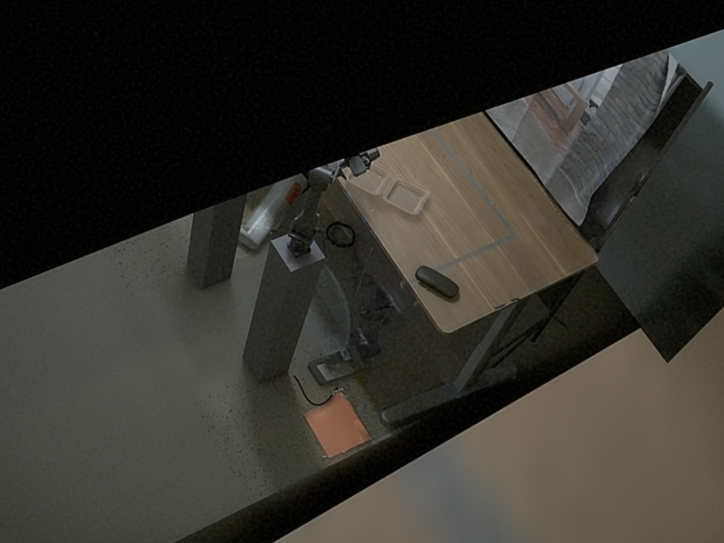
> Give the depth of the glasses case at <445, 289> relative to the camera. (Unit: metres) A rough figure will do.
3.6 meters
> Check if the surface at <565, 348> is closer to camera than the surface at <516, 139>. Return a boolean.
false
> The surface at <335, 265> and the clear clamshell container at <384, 182>: which of them is farther from the lens?
the surface at <335, 265>
